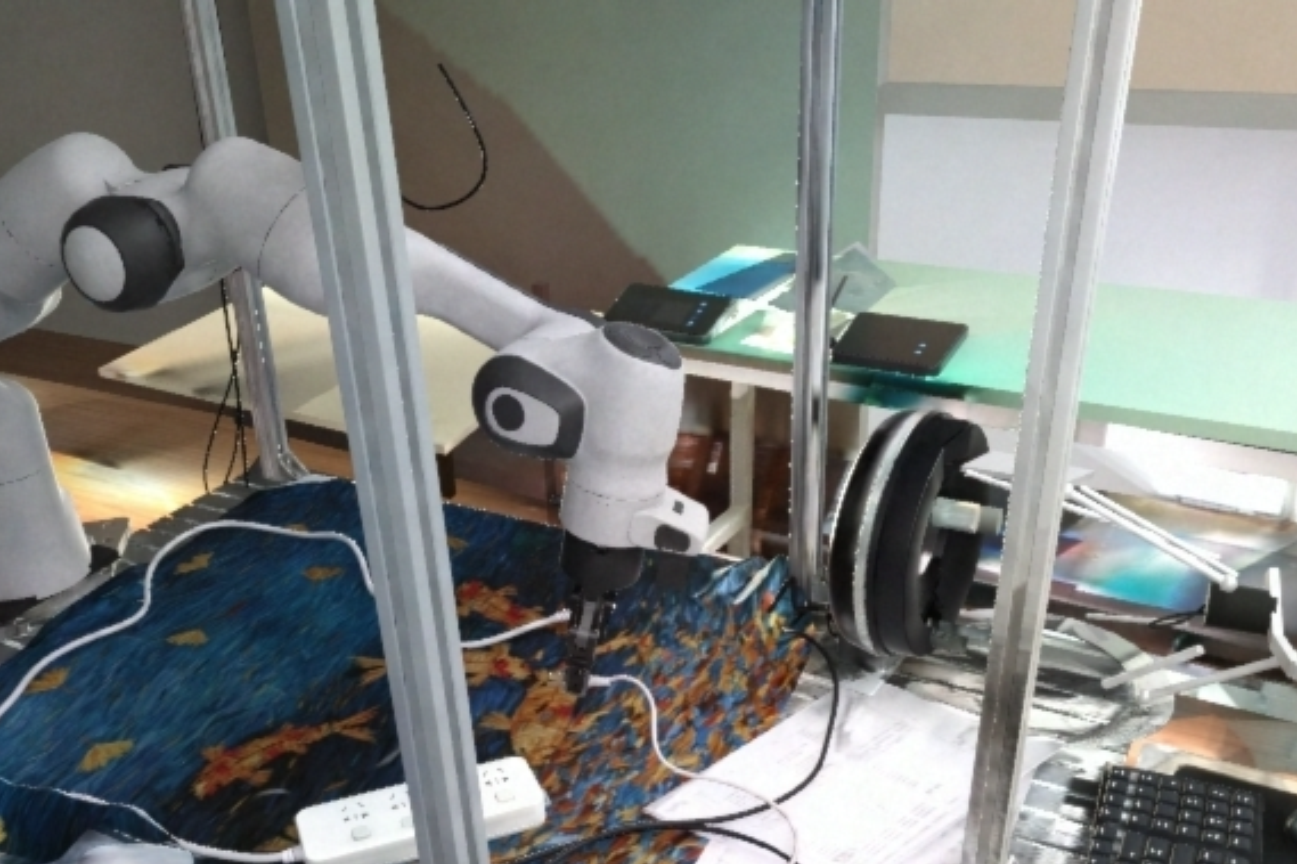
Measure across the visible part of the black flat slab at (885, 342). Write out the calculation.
Actual size: about 19.3 cm
Edge pixels: (839, 337), (956, 352)
Size in pixels = sqrt((956 - 839)^2 + (352 - 337)^2) = 118 px
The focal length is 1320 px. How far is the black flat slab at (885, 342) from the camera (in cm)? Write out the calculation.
Depth = focal length * actual size / size in pixels = 1320 * 19.3 / 118 = 215.9 cm
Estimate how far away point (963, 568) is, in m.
1.353
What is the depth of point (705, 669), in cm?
135.6
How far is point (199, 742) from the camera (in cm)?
128.5
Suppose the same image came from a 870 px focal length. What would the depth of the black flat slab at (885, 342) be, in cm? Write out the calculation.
Depth = focal length * actual size / size in pixels = 870 * 19.3 / 118 = 142.3 cm
